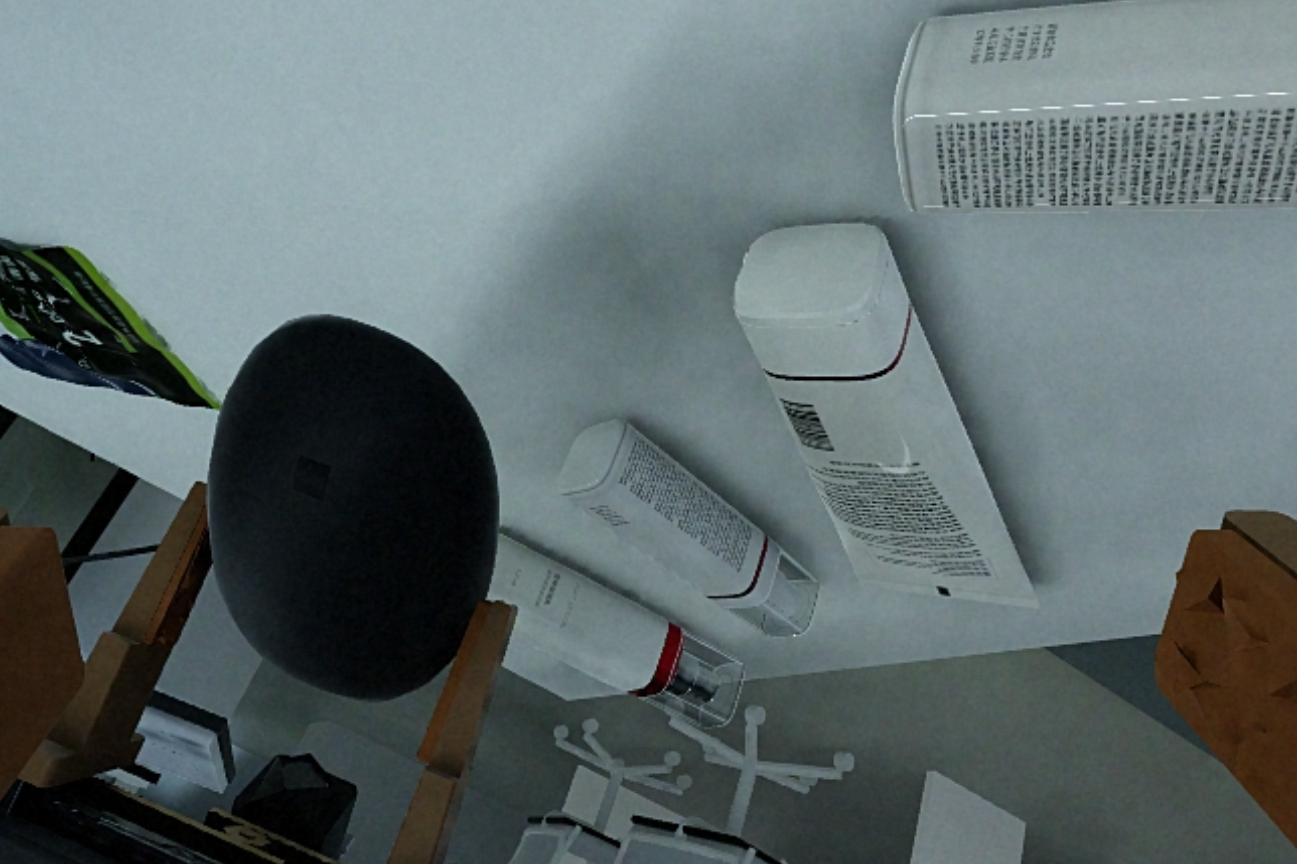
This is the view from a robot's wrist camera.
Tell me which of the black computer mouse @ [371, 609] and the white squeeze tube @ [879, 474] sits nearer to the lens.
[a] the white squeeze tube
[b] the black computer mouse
b
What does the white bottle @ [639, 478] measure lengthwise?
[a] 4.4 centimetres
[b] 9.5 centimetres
b
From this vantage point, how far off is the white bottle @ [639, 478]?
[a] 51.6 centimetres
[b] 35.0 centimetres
b
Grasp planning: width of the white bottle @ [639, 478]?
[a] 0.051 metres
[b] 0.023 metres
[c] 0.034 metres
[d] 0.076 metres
c
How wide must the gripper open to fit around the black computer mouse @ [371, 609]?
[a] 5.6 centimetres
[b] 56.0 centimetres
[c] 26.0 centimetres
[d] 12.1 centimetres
a
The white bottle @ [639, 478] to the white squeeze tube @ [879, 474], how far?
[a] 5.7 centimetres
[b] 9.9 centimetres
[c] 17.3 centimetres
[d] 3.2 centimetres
b
